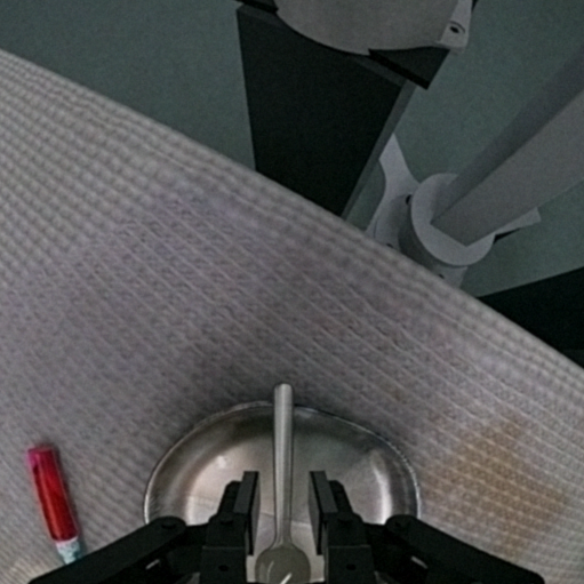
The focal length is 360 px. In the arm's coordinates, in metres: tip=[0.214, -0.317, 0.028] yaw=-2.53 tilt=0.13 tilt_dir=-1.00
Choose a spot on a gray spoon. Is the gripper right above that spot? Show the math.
Gray spoon: at (284, 569)
Where the gripper would land: (283, 485)
Offset right in the picture: about 0.000 m
Offset up in the picture: about -0.060 m
Picture right, in the arm's axes = (cos(yaw), sin(yaw)) = (cos(-2.53), sin(-2.53)) = (-0.819, -0.574)
Picture up, in the arm's axes = (-sin(yaw), cos(yaw)) = (0.574, -0.819)
Move = offset right * picture right + offset up * picture up = 0.000 * (-0.819, -0.574) + (-0.060) * (0.574, -0.819) = (-0.034, 0.049) m
New position = tip + move = (0.214, -0.317) + (-0.034, 0.049) = (0.180, -0.268) m
Length of the move = sqrt((-0.034)^2 + 0.049^2) = 0.060 m
Lined up (within 0.02 m)? 0.060 >= 0.02, so no
